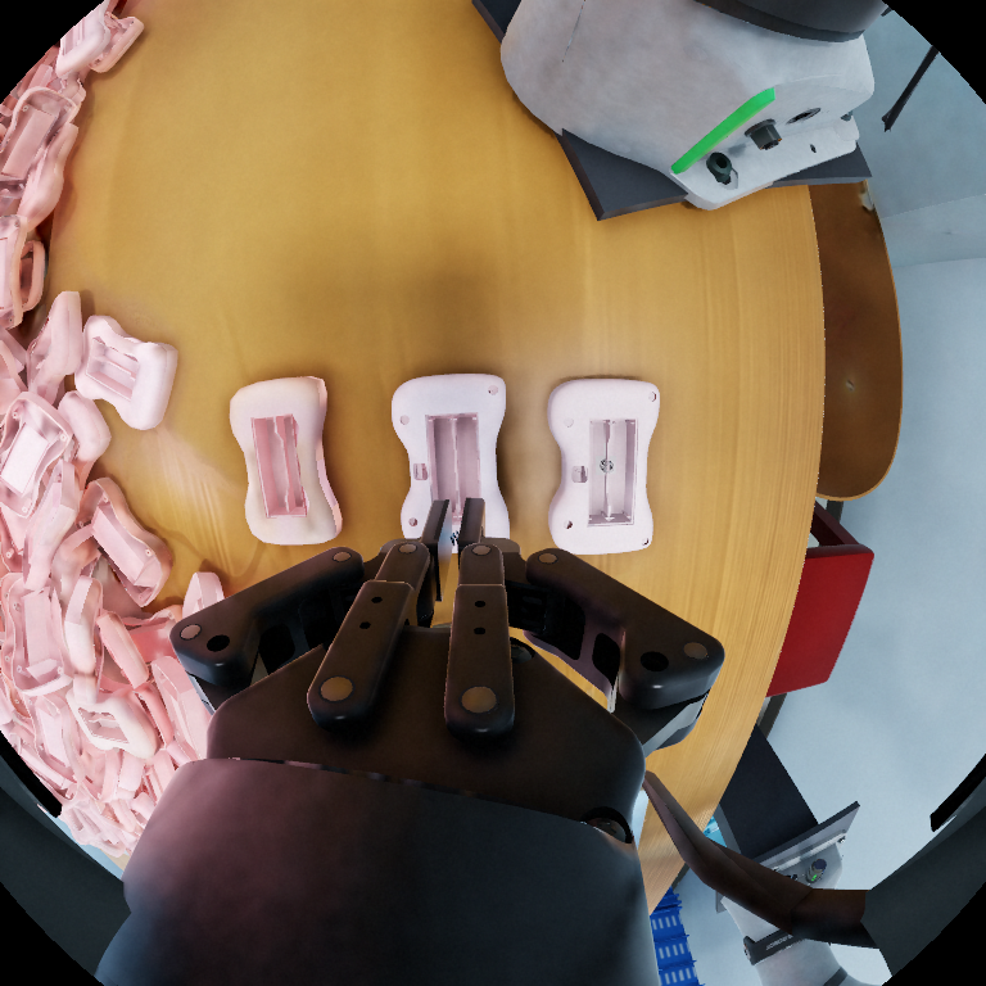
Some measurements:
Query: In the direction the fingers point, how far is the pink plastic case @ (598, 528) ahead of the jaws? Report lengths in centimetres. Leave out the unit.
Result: 3
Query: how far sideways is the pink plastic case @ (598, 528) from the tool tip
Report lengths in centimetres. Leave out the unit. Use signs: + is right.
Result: +6
